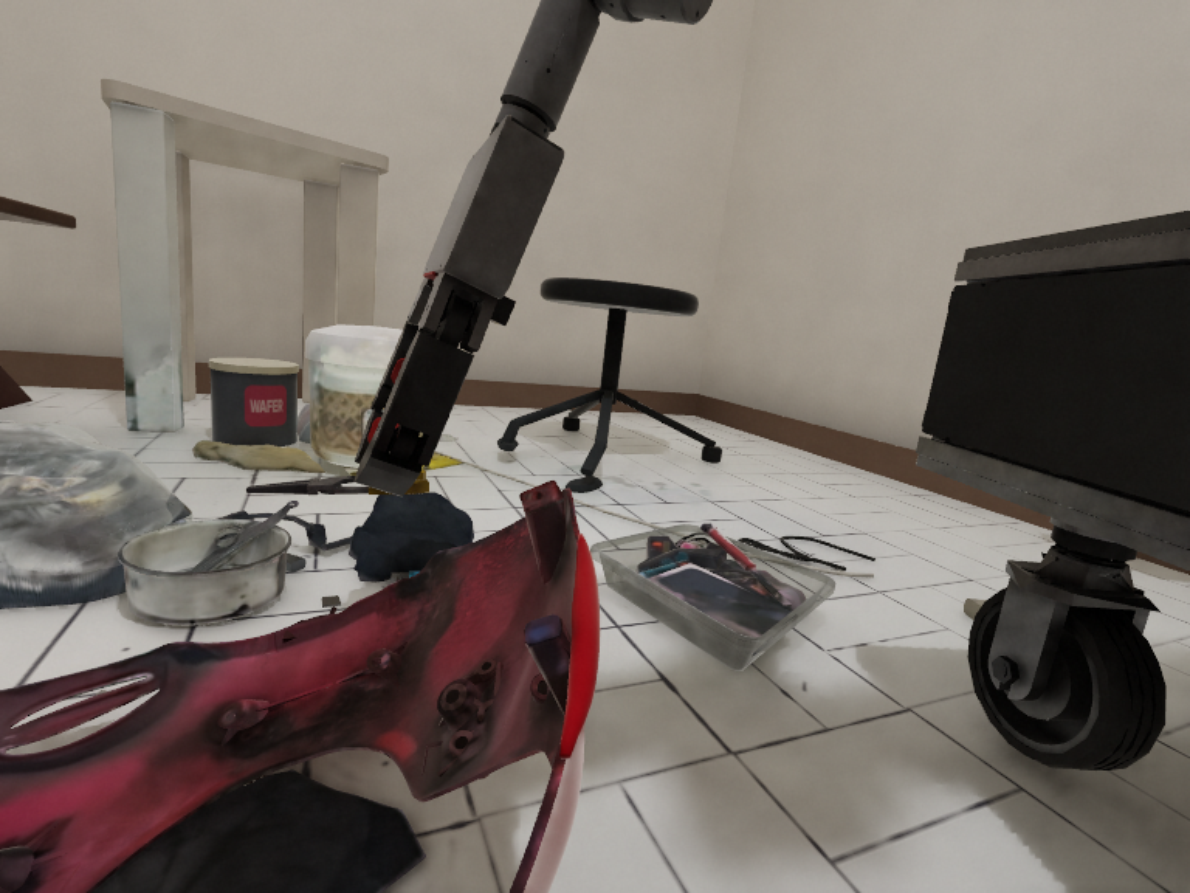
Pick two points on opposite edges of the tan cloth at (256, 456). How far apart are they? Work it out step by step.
True size ≈ 23.1 cm
Endpoints: (192, 452), (314, 461)
Size in the image = √((314 − 192)² + (461 − 452)²) = 122 px
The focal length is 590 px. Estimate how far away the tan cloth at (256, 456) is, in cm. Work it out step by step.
Distance = focal length × true size ÷ size in the image = 590 × 23.1 ÷ 122 = 111.7 cm
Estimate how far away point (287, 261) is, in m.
1.714
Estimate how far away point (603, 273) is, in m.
2.120
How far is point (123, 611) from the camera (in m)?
0.556
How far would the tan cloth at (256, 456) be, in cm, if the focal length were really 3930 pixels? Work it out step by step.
Distance = focal length × true size ÷ size in the image = 3930 × 23.1 ÷ 122 = 744.1 cm
